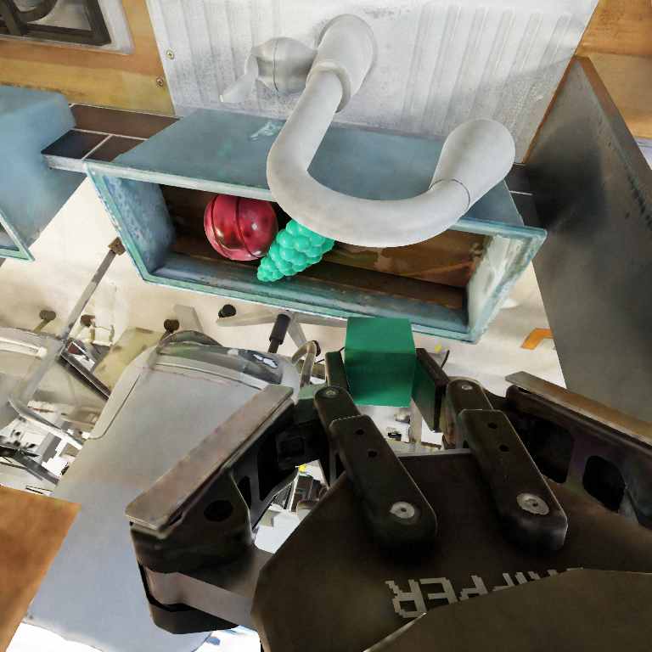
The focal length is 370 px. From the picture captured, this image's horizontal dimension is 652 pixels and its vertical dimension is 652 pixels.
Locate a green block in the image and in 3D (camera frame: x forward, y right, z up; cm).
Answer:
(385, 357), at (15.0, 2.4, -1.3)

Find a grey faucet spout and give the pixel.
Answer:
(351, 218)

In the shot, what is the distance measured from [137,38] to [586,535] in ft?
1.40

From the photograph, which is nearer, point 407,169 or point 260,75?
point 407,169

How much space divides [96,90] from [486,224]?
0.38 m

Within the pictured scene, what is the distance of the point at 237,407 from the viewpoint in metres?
0.86

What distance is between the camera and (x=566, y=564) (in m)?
0.07

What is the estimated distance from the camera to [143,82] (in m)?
0.34

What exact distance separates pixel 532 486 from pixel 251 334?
1643 mm

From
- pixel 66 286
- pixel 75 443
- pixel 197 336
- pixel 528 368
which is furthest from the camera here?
pixel 66 286

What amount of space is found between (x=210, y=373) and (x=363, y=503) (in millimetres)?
879

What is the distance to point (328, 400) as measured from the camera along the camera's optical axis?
12.0cm

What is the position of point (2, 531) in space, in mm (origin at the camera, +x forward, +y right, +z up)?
(101, -89, -56)

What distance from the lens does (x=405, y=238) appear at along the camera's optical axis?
154 millimetres

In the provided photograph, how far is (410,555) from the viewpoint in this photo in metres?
0.07

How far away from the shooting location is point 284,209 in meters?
0.16

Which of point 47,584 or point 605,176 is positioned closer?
point 605,176

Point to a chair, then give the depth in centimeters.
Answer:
(57, 373), 128.0 centimeters

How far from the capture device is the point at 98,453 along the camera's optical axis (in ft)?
2.59

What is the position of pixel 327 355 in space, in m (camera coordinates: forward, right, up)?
(0.163, 0.001, -0.013)
